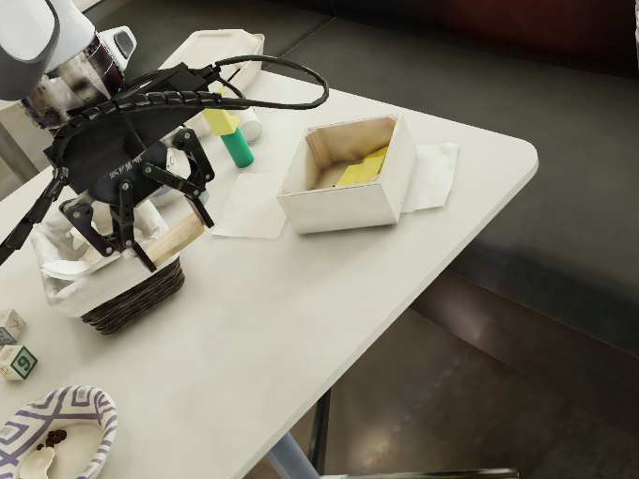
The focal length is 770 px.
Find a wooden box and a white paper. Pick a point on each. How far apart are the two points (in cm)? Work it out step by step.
Wooden box: at (359, 204), depth ≈ 87.1 cm
White paper: at (421, 187), depth ≈ 91.7 cm
Gap in the image plane ≈ 7.7 cm
Depth gap = 91.7 - 87.1 = 4.6 cm
Distance = sqrt(gap in the image plane^2 + depth gap^2) = sqrt(7.7^2 + 4.6^2) = 9.0 cm
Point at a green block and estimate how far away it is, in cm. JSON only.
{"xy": [234, 142], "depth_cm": 104.8}
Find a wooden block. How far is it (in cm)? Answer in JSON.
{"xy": [165, 252], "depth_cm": 75.6}
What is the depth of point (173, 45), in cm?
215.3
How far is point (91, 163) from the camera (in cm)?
59.0
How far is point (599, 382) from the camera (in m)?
1.36
